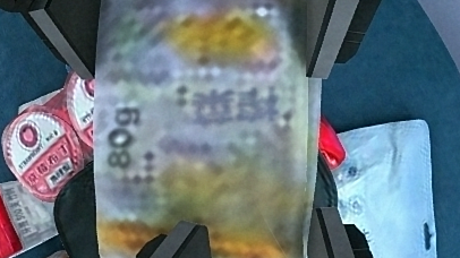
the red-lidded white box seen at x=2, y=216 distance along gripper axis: 9.1 cm
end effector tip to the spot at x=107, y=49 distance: 7.3 cm
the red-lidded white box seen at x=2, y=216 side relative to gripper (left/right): left
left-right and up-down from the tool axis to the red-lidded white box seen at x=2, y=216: left by 21.6 cm and down by 7.8 cm
